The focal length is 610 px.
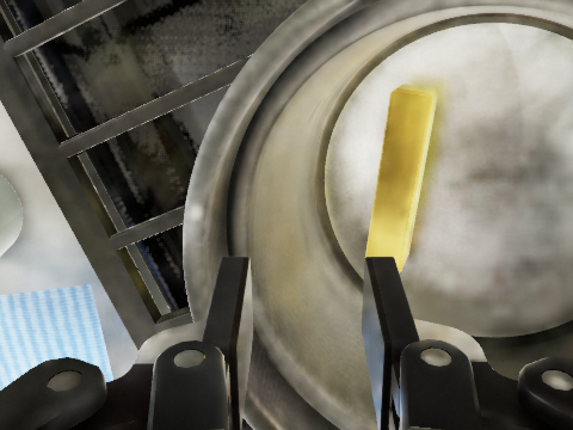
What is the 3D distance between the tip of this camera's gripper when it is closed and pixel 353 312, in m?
0.118

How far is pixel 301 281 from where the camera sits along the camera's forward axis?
0.242 metres

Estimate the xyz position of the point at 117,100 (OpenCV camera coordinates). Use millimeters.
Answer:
(-90, -61, 330)

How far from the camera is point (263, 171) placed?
20.5 cm

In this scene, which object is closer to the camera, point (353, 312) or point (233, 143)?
point (233, 143)

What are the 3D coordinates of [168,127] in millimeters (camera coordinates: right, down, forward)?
(-66, -49, 347)

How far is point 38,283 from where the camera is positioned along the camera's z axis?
0.364 m

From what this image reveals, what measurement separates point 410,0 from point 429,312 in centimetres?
15.3

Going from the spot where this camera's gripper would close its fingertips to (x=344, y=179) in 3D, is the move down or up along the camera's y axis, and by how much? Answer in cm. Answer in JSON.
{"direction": "up", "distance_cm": 3.4}

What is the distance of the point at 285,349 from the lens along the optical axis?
0.214 meters

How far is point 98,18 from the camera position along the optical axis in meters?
0.326

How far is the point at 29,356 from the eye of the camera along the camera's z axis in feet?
1.099

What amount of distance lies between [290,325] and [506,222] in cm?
10.0

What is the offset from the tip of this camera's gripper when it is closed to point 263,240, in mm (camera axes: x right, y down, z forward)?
(-13, -10, 68)

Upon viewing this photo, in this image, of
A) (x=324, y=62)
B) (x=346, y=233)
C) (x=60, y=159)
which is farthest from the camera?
(x=60, y=159)

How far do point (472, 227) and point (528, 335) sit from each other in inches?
2.11

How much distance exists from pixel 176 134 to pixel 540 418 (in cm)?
28.4

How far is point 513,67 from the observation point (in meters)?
0.233

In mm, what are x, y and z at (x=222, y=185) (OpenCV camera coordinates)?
(-20, -9, 193)

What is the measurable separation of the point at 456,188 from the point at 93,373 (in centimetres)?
18.7

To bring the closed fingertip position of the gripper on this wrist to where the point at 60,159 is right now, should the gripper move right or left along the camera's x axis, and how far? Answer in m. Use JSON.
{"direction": "left", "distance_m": 0.114}

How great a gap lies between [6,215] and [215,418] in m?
0.278

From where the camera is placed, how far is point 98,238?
0.307 meters

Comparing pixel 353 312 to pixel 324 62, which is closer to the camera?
pixel 324 62

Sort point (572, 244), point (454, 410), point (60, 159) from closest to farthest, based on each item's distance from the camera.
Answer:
point (454, 410), point (572, 244), point (60, 159)

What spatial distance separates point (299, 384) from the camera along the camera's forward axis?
0.699ft

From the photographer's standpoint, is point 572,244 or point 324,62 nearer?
point 324,62
